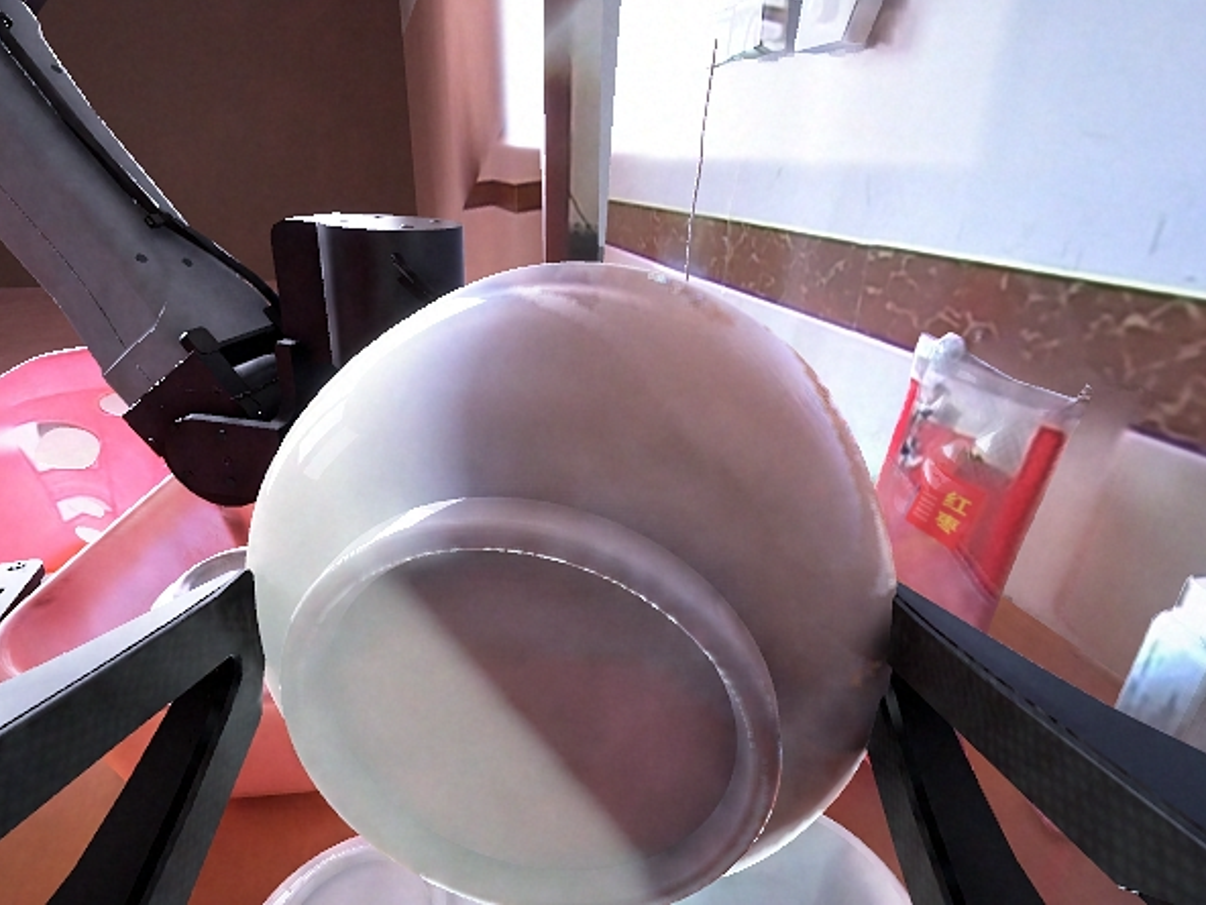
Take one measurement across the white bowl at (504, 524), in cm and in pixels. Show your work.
Real size ≈ 8.9 cm
Opposite edges: (430, 303), (717, 878)
Size in the image = √((717 - 430)² + (878 - 303)²) = 643 px
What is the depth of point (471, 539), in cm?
7.1
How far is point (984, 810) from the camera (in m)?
0.079
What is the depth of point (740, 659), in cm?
7.2
